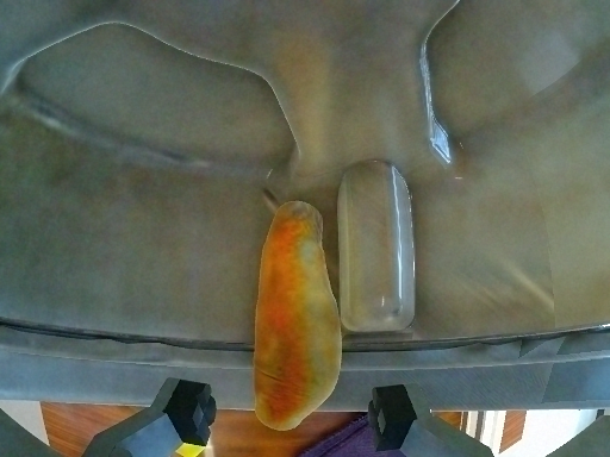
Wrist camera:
> What distance is the elongated toy food at (290, 313) from the camera at? Use a full sentence.
The elongated toy food at (290, 313) has a depth from the camera of 8.6 centimeters.
> Please compare the surface at (578, 232) and the surface at (153, 158) and say which is nearer to the camera. Use a full sentence.
Comparing the surface at (578, 232) with the surface at (153, 158), the nearer to the camera is the surface at (578, 232).
> What's the camera's distance to the surface at (107, 335)? Use a full sentence.
The picture puts the surface at (107, 335) at a depth of 8.5 centimeters.
> Which one's further back, the surface at (286, 89) or the surface at (175, 113)? Use a full sentence.
Between the surface at (286, 89) and the surface at (175, 113), the greater distance from the camera belongs to the surface at (175, 113).
> how about the surface at (26, 186), is it farther than 2.7 centimeters from the camera
Yes
